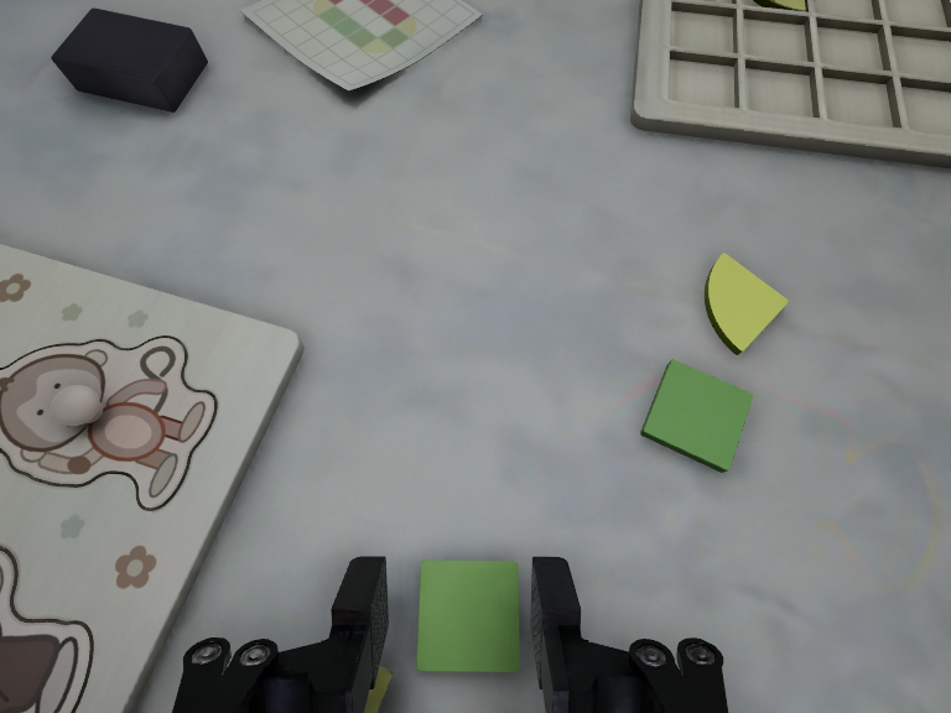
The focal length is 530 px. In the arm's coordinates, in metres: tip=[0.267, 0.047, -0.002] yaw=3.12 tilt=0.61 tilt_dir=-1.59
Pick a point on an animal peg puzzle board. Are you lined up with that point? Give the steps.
Animal peg puzzle board: pixel (135, 591)
Where the gripper would land, going straight down: (461, 596)
Offset right in the image ≈ -0.083 m
Offset up in the image ≈ 0.001 m
Image right, in the arm's axes = (cos(yaw), sin(yaw)) = (cos(3.12), sin(3.12)) = (-1.000, 0.022)
Image up, in the arm's axes = (-sin(yaw), cos(yaw)) = (-0.022, -1.000)
Move = offset right × image right + offset up × image up = -0.083 × (-1.000, 0.022) + 0.001 × (-0.022, -1.000) = (0.083, -0.003) m
Goal = tip + move = (0.267, 0.047) + (0.083, -0.003) = (0.350, 0.044) m
Length of the move = √(0.083² + (-0.003)²) = 0.083 m
Lined up (within 0.02 m)? 0.083 ≥ 0.02, so no
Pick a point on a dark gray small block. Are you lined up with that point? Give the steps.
Dark gray small block: pixel (105, 69)
Where the gripper would land, going straight down: (461, 596)
Offset right in the image ≈ -0.131 m
Offset up in the image ≈ 0.176 m
Image right, in the arm's axes = (cos(yaw), sin(yaw)) = (cos(3.12), sin(3.12)) = (-1.000, 0.022)
Image up, in the arm's axes = (-sin(yaw), cos(yaw)) = (-0.022, -1.000)
Move = offset right × image right + offset up × image up = -0.131 × (-1.000, 0.022) + 0.176 × (-0.022, -1.000) = (0.127, -0.179) m
Goal = tip + move = (0.267, 0.047) + (0.127, -0.179) = (0.394, -0.132) m
Length of the move = √(0.127² + (-0.179)²) = 0.219 m
Lined up (within 0.02 m)? 0.219 ≥ 0.02, so no
